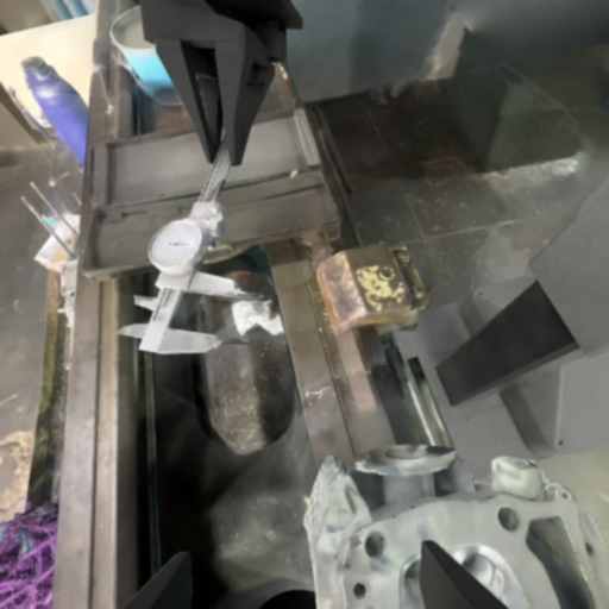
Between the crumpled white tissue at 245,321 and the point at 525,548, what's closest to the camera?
It looks like the point at 525,548 is nearer.
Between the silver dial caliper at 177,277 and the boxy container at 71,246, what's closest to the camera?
It looks like the silver dial caliper is nearer.
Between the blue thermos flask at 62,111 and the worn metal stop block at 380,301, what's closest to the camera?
It looks like the worn metal stop block is nearer.
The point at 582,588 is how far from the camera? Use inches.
7.4 inches.
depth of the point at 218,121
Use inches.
The depth is 10.5 inches.
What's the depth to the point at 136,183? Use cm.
The point at 136,183 sits about 45.4 centimeters away.
